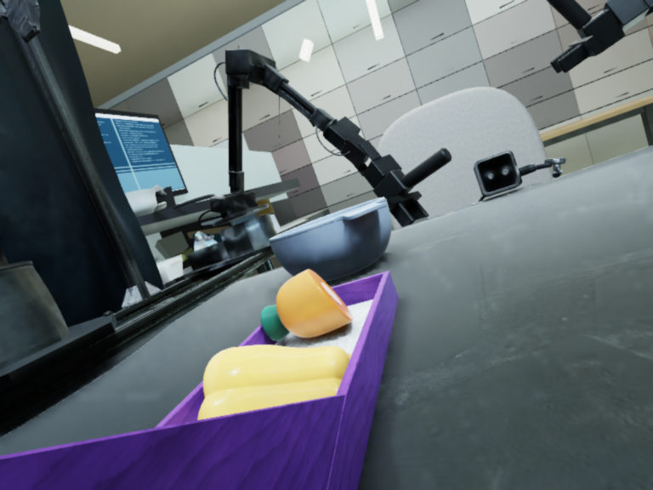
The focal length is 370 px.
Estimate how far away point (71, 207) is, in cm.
61.1
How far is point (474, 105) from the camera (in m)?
1.036
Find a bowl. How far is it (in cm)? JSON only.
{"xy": [332, 235], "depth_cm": 30.8}
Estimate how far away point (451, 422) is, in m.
0.107
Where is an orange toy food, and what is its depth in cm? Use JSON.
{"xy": [308, 310], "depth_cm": 18.5}
